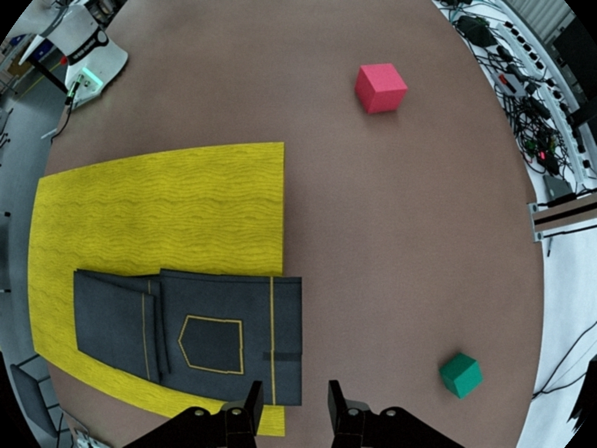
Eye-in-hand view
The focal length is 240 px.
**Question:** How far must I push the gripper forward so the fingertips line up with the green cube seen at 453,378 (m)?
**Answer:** About 0.130 meters.

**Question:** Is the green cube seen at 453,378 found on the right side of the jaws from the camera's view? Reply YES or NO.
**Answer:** YES.

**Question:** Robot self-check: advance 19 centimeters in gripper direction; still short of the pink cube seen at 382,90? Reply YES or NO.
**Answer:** NO.

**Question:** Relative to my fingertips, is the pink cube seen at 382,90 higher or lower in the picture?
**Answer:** Higher.

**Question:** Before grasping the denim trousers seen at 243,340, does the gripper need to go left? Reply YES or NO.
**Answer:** YES.

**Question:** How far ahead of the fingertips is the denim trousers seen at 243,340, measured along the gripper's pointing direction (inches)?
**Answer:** About 3.5 inches.

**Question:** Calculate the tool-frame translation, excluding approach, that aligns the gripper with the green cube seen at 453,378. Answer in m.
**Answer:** Right: 0.233 meters, down: 0.098 meters.

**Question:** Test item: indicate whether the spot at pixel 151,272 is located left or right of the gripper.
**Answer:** Left.

